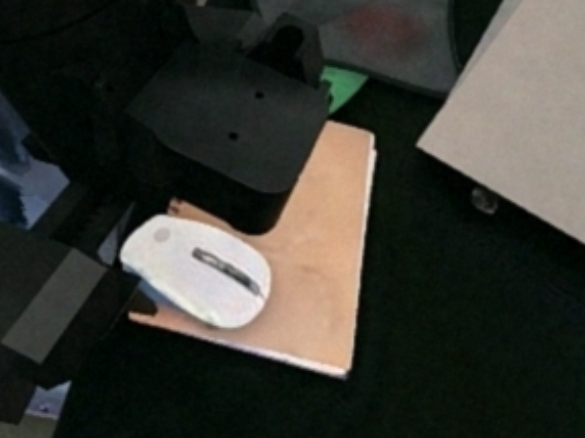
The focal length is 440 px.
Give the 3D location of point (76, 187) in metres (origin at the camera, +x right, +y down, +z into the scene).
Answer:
(-0.082, -0.013, 0.162)

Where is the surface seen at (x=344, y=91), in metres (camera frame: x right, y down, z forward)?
(0.047, -0.120, 0.402)

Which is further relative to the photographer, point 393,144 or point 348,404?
point 393,144

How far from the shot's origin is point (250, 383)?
0.921 feet

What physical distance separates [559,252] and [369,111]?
0.20 m

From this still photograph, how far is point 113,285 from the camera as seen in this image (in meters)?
0.15

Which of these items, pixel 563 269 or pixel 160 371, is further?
pixel 563 269

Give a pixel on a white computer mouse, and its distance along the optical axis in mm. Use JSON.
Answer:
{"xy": [174, 263], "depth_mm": 261}

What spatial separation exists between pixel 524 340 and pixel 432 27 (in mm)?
330

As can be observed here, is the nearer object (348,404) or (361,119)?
(348,404)

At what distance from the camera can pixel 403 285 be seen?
33.7 centimetres

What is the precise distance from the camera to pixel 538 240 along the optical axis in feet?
1.26

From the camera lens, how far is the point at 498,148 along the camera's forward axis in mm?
319

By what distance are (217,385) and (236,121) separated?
195 millimetres

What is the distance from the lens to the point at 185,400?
0.27 meters

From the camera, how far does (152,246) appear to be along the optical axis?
0.866 ft

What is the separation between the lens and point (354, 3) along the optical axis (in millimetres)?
484

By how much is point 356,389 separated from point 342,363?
2.0cm
